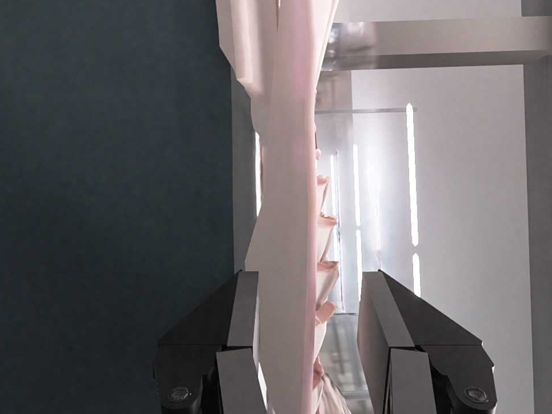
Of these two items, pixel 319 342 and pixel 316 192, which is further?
pixel 319 342

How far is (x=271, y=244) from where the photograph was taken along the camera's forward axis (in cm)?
15.4

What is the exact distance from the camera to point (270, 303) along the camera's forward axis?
152 mm

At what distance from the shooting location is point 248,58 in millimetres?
130

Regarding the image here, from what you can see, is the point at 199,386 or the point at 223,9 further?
the point at 223,9

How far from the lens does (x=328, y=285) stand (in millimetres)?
580

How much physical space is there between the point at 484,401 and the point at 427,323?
27 mm

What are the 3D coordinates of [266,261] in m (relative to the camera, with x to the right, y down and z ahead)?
(-0.003, 0.018, 0.156)

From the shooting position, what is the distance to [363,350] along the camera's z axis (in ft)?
0.45

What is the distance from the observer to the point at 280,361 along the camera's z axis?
146 millimetres

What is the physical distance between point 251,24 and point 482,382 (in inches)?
4.43

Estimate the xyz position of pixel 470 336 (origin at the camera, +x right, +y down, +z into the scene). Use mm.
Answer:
(47, 31, 111)

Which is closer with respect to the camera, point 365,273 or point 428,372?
point 428,372

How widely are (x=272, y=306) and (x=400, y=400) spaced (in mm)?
65

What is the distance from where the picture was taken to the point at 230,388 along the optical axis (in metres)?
0.09

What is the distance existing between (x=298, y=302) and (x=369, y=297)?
0.90 inches

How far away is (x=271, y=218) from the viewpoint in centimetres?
15.6
